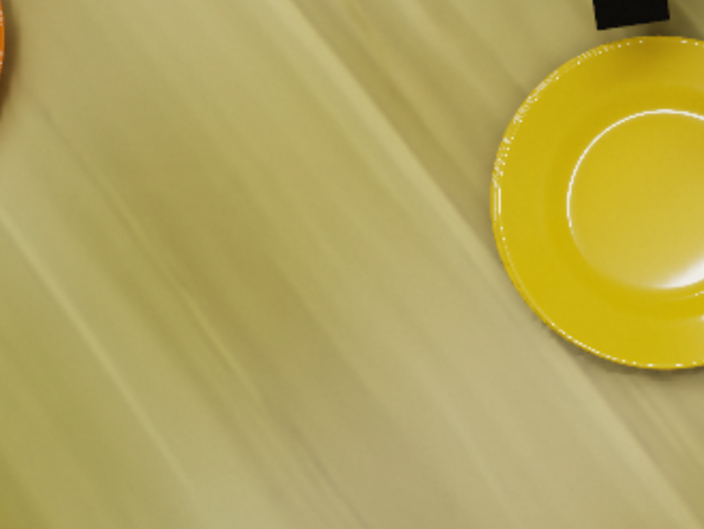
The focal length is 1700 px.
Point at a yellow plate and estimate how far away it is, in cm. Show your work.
Pixel: (619, 202)
Opposite edges: (663, 36), (663, 370)
Size in pixels = 370 − 36 = 334 px
Real size ≈ 14.5 cm
Distance = focal length × real size ÷ size in pixels = 1700 × 14.5 ÷ 334 = 73.8 cm
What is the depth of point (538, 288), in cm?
73.3
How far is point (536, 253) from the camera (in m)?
0.738
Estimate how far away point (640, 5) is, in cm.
65.9
